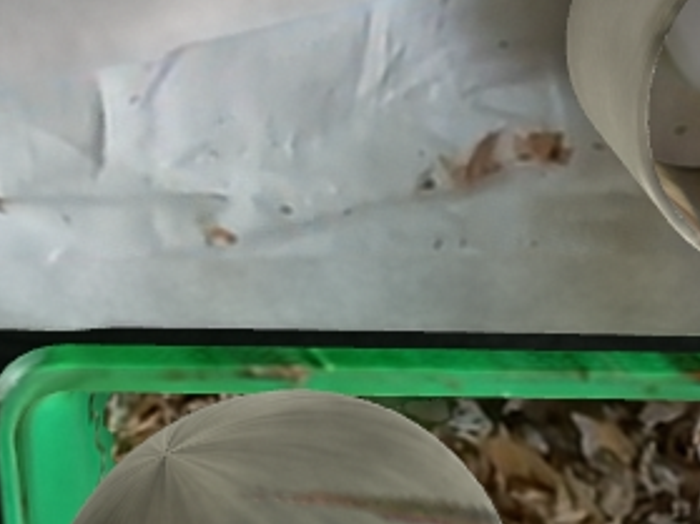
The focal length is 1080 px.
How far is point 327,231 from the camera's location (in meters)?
0.369

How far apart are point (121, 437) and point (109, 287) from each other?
5.4cm

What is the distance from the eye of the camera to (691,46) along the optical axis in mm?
345

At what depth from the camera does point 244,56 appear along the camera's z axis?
1.136 feet

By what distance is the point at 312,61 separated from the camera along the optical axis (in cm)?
34.7

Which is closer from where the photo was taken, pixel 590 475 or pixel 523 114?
pixel 523 114

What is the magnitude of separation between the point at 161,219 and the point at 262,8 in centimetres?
8.0

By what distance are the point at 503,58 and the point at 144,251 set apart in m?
0.138

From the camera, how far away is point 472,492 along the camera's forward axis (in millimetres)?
188

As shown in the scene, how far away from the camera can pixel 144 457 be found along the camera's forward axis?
0.187 meters

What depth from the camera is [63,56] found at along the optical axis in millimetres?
346

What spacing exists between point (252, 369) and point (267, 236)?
60 mm

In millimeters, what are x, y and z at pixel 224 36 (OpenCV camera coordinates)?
(-40, -72, 344)

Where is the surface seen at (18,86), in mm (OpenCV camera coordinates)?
(-108, -57, 350)

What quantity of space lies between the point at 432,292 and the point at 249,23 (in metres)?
0.111

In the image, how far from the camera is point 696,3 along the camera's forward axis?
1.115 ft

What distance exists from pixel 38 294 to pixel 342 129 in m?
0.123

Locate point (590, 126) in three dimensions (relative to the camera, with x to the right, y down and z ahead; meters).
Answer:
(0.079, -0.045, 0.355)

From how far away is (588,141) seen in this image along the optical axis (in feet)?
1.170
